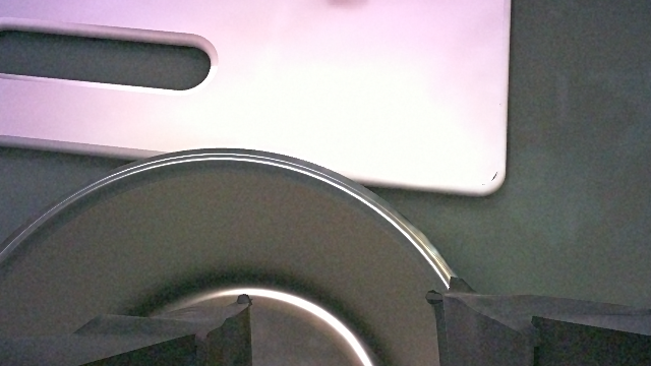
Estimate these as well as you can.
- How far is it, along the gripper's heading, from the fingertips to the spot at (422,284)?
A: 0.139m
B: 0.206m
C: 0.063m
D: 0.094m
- C
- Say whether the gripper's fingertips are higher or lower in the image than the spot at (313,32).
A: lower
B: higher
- A
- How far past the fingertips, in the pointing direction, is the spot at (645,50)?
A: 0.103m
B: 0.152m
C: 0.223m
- B
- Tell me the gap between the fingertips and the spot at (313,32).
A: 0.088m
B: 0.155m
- B
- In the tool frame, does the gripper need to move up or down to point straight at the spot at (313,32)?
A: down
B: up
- B
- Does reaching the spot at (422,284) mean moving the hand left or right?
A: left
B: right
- B
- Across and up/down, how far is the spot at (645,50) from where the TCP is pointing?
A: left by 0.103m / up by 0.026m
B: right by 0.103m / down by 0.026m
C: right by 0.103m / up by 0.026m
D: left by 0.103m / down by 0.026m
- C
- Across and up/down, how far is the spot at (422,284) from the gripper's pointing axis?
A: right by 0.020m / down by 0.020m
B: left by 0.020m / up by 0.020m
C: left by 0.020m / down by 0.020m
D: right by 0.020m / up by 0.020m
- A
